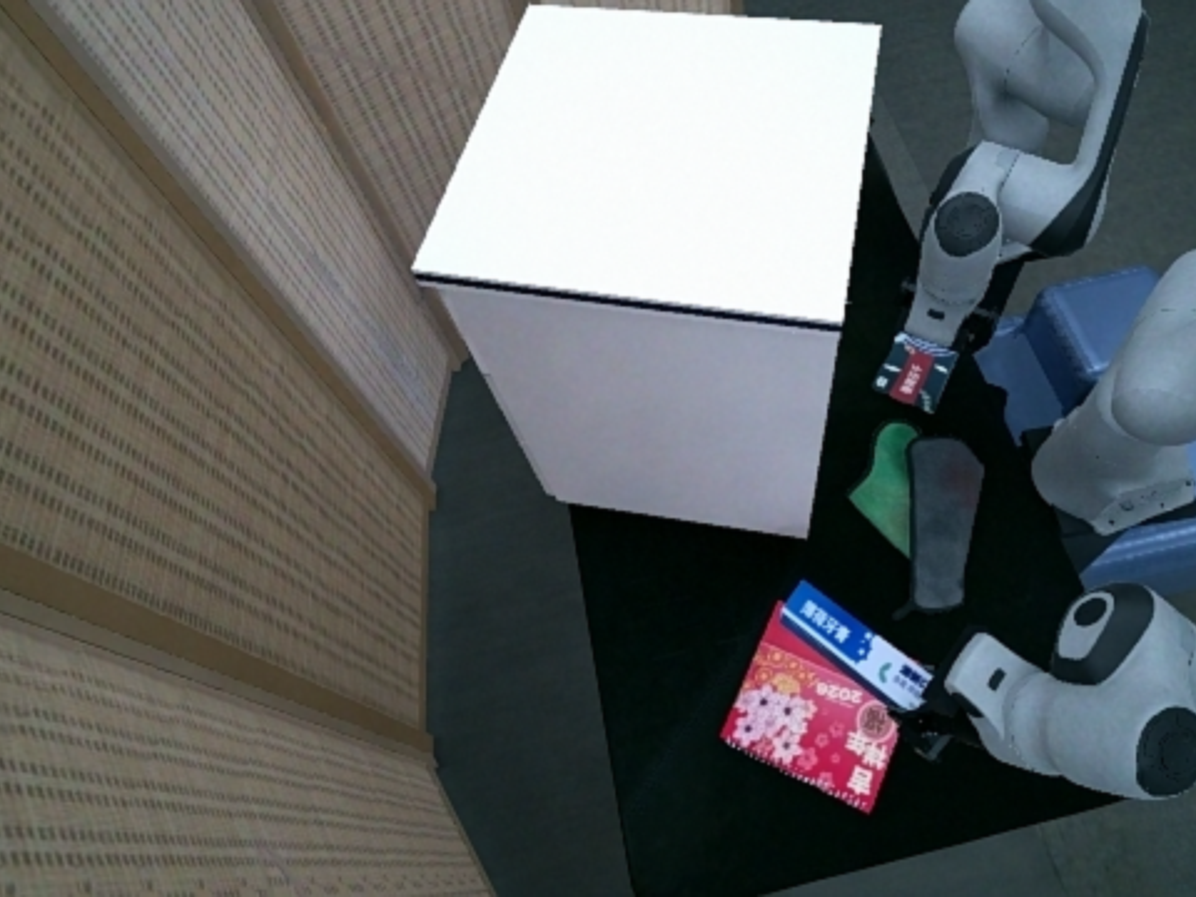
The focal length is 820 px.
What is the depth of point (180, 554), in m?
1.055
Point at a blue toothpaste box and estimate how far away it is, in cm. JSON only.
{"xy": [838, 636], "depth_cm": 95.1}
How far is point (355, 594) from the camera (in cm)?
155.7
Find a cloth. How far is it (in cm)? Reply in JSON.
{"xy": [933, 499], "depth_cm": 119.4}
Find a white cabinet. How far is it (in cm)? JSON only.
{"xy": [624, 198], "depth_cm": 77.8}
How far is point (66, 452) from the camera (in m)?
0.887
